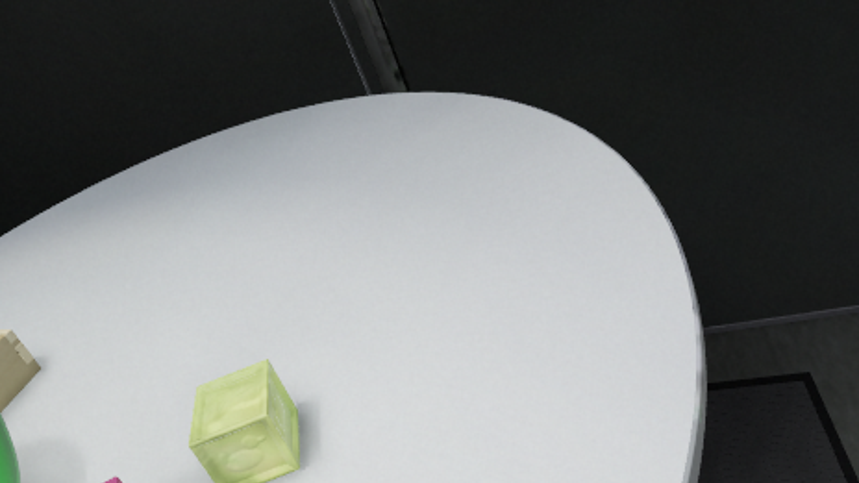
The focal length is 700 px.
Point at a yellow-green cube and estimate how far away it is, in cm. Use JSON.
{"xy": [256, 422], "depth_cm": 44.0}
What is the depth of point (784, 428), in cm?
115.8
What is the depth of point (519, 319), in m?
0.515
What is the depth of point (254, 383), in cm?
47.1
